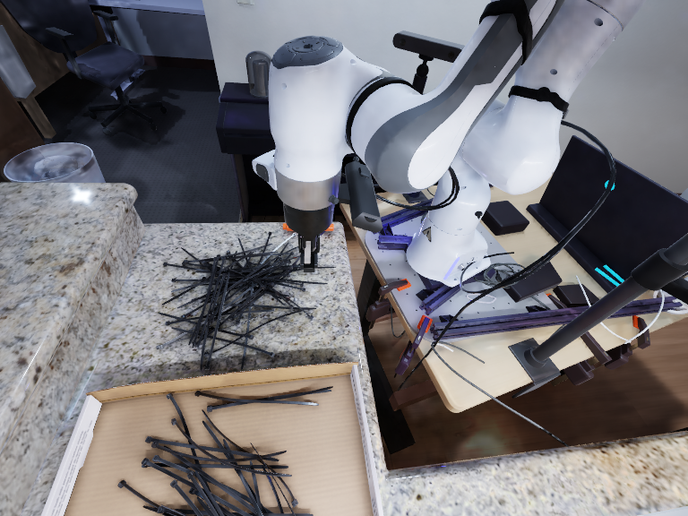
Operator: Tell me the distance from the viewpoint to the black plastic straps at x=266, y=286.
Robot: Estimated at 0.630 m.
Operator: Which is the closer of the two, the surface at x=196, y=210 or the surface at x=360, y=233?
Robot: Going with the surface at x=360, y=233.
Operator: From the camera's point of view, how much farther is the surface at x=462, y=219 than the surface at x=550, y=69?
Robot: Around 0.190 m deeper.
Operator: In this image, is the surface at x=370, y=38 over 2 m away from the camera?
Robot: No.
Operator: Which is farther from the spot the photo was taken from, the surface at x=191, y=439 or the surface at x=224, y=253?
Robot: The surface at x=224, y=253 is further.
